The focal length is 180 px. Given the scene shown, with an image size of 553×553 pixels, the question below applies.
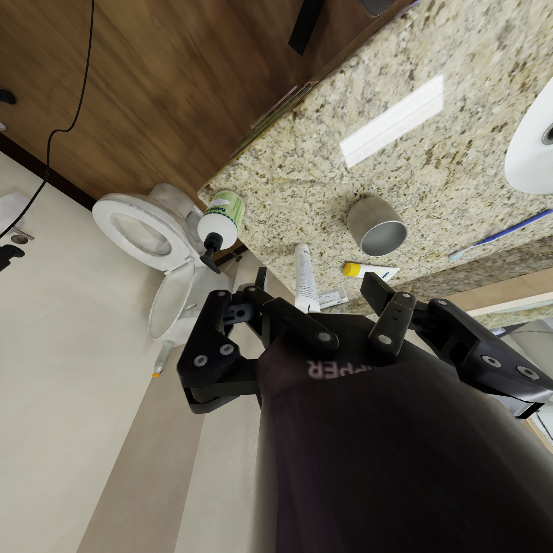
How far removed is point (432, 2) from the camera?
21.1 cm

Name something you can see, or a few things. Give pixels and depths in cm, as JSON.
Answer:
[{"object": "green soap pump bottle", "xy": [222, 211], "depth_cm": 30.4}, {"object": "toilet seat", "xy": [119, 206], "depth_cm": 82.2}, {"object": "toilet lid", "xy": [177, 289], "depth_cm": 98.2}, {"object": "grey cup", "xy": [379, 223], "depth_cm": 30.2}]

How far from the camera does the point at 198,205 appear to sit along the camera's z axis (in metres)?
1.25

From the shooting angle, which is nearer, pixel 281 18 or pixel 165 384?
pixel 281 18

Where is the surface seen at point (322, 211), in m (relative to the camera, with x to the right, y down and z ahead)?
(0.103, -0.146, 0.401)

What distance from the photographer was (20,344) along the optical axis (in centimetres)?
77.8

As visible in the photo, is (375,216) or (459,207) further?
(459,207)

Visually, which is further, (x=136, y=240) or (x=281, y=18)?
(x=136, y=240)

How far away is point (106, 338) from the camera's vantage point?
1.02 m

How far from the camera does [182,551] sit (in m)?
0.51

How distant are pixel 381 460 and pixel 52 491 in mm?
1399

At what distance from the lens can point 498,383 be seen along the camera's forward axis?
0.07 m

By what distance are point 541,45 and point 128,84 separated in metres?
1.32

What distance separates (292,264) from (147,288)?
1264 millimetres

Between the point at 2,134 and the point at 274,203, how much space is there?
5.572 feet

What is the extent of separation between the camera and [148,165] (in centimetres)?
107.5

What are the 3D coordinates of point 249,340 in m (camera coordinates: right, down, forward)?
(-0.124, 0.296, 0.837)

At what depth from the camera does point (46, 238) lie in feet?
3.17
